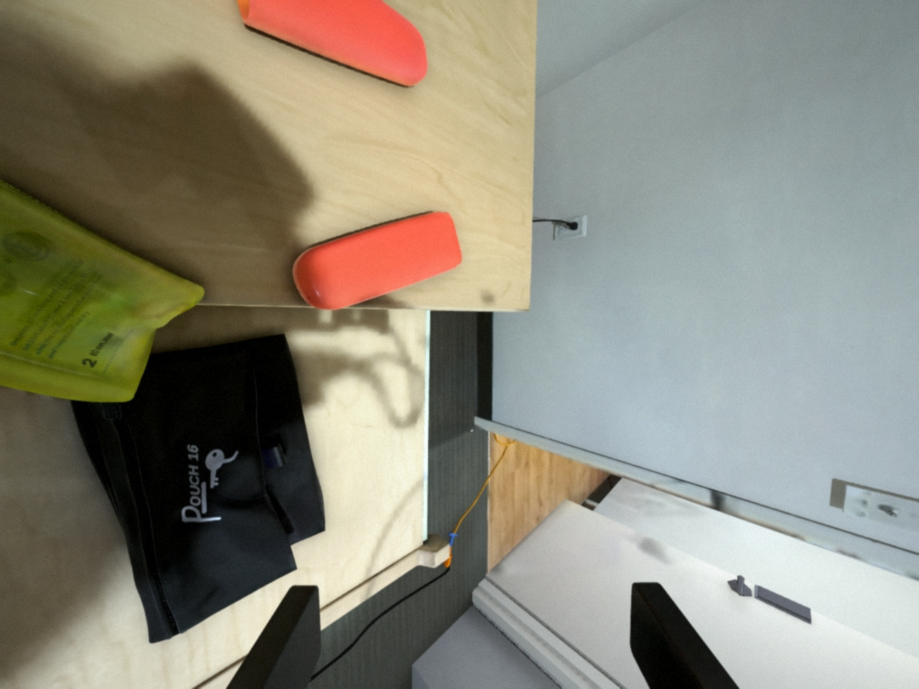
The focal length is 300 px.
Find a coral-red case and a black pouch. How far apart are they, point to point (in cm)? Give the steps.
Coral-red case: pixel (401, 263), depth ≈ 19.5 cm
Black pouch: pixel (212, 514), depth ≈ 18.9 cm
Offset in the image plane ≈ 19.9 cm
Depth offset = 19.5 - 18.9 = 0.6 cm
Total distance = √(offset in the image plane² + depth offset²) = √(19.9² + 0.6²) = 19.9 cm
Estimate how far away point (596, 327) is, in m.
1.015
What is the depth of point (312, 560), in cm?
25.8
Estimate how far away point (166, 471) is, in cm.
16.5
